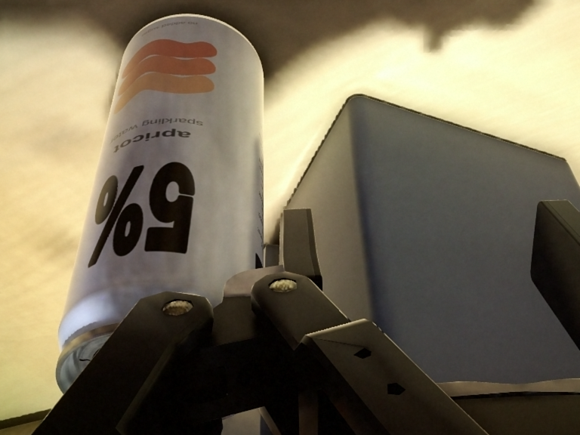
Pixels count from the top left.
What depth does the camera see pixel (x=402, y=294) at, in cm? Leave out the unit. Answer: 22.3
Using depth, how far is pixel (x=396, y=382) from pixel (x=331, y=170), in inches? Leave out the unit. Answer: 8.1
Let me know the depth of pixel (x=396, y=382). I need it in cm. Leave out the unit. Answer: 9.1
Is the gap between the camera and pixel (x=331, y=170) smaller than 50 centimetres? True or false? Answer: True.
